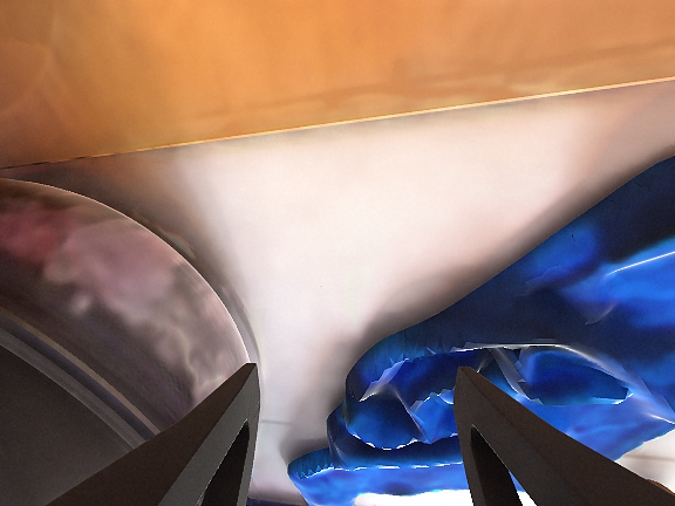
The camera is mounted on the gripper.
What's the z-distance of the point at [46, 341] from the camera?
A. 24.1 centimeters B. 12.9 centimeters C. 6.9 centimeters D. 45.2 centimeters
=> B. 12.9 centimeters
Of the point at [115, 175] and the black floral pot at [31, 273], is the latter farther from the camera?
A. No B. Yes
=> A. No
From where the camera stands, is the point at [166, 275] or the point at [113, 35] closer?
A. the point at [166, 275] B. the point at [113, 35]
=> B. the point at [113, 35]
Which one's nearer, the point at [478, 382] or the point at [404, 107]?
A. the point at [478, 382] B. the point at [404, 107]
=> A. the point at [478, 382]
